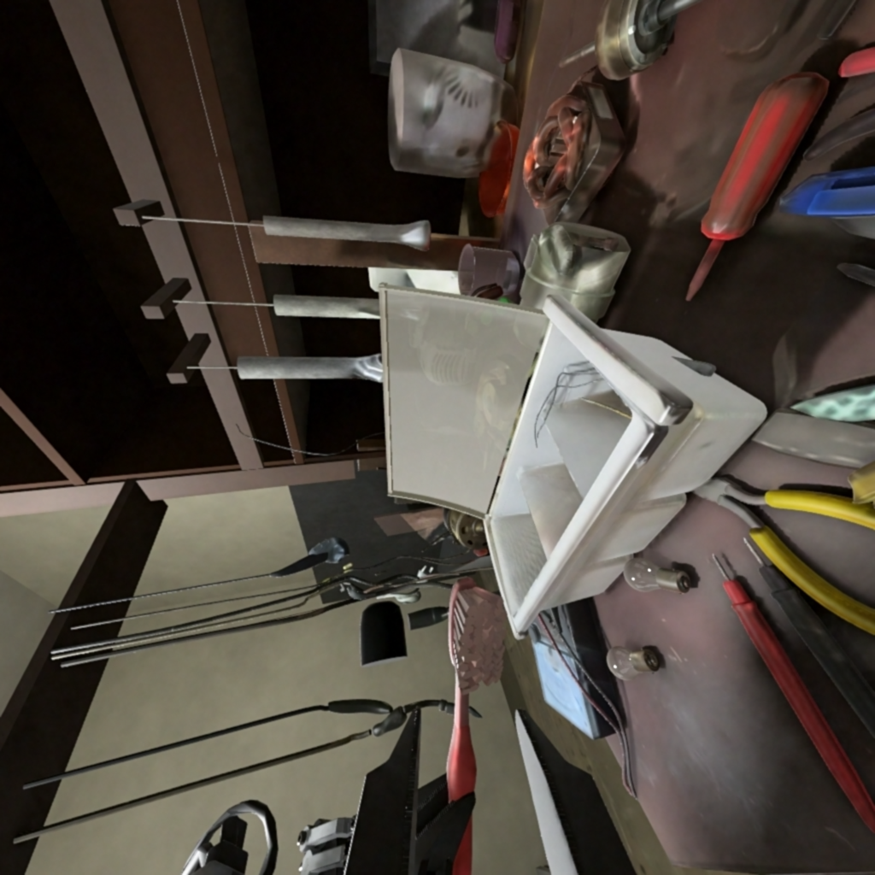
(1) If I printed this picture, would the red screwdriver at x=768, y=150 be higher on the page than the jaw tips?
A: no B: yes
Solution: B
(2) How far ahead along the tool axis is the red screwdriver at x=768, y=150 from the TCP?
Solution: 0.7 inches.
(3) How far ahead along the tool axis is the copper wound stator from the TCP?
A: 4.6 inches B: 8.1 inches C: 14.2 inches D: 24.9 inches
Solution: A
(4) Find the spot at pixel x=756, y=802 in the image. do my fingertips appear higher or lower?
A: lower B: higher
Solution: B
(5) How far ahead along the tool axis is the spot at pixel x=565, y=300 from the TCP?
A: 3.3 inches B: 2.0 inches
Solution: A
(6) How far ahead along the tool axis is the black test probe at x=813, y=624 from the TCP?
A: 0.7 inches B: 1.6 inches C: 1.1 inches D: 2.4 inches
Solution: B
